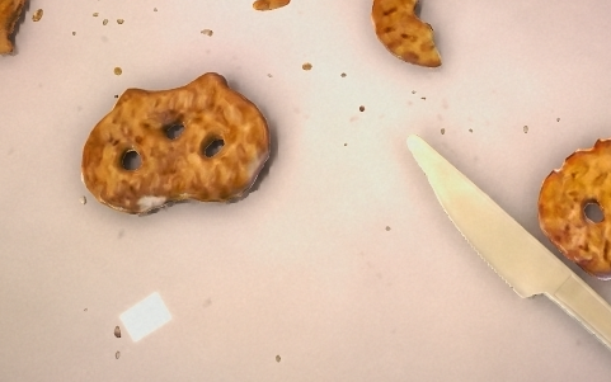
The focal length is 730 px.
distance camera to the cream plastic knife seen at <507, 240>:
0.222 metres
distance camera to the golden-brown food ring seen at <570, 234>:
0.218 metres
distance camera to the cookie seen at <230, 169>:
0.233 metres
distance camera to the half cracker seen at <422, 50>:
0.238 metres
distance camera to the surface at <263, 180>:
0.238 metres
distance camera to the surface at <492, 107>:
0.236 metres
